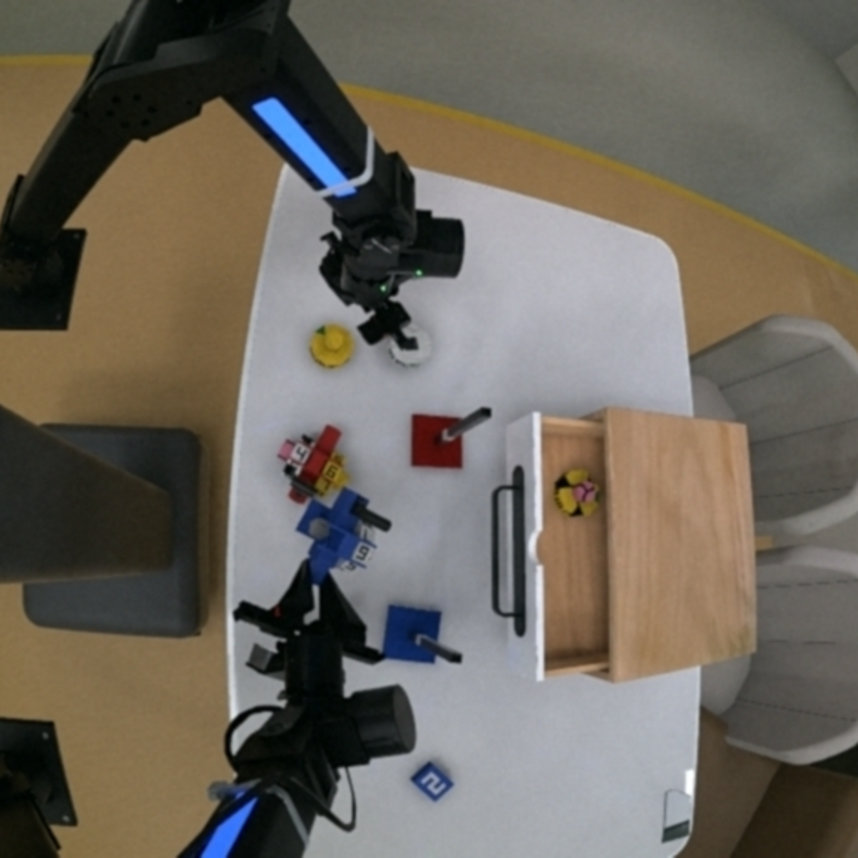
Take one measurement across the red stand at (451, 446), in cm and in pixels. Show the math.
Physical size: about 7.7 cm
Edges: (451, 417), (451, 469)
Size in the image = 469 - 417 = 52 px
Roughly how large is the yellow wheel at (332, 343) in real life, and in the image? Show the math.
Physical size: about 6.4 cm
Edges: (332, 324), (332, 369)
Size in the image = 369 - 324 = 45 px
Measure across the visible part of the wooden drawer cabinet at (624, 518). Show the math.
Physical size: about 34.5 cm
Edges: (624, 408), (624, 681)
Size in the image = 681 - 408 = 273 px
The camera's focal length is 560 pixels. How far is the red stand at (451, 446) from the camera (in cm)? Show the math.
Distance = focal length * physical size / size in the image = 560 * 7.7 / 52 = 82.9 cm
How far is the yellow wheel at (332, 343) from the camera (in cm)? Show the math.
Distance = focal length * physical size / size in the image = 560 * 6.4 / 45 = 79.6 cm
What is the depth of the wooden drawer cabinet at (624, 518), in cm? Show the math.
Distance = focal length * physical size / size in the image = 560 * 34.5 / 273 = 70.8 cm
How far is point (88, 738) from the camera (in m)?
1.010
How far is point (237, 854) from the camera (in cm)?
21.6
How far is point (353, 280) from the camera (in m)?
0.554
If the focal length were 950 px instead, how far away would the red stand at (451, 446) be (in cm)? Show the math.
Distance = focal length * physical size / size in the image = 950 * 7.7 / 52 = 140.7 cm
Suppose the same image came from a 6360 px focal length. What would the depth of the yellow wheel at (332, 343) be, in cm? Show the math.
Distance = focal length * physical size / size in the image = 6360 * 6.4 / 45 = 904.5 cm
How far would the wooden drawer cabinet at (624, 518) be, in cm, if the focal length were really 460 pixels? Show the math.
Distance = focal length * physical size / size in the image = 460 * 34.5 / 273 = 58.1 cm
